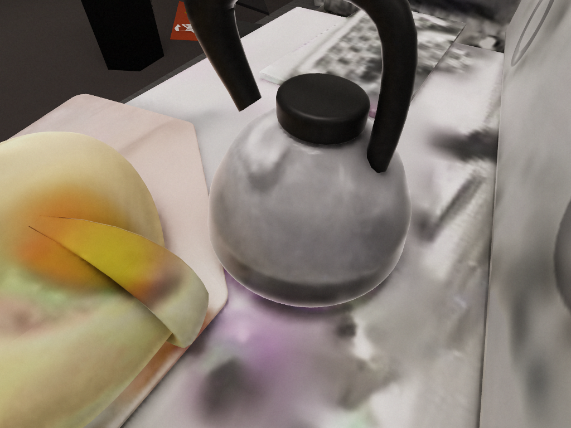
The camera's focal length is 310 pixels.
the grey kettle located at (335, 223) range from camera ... 135 millimeters.
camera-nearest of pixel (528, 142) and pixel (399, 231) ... Pixel (399, 231).
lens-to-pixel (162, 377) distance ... 152 millimeters.
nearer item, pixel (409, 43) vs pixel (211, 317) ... Pixel (409, 43).
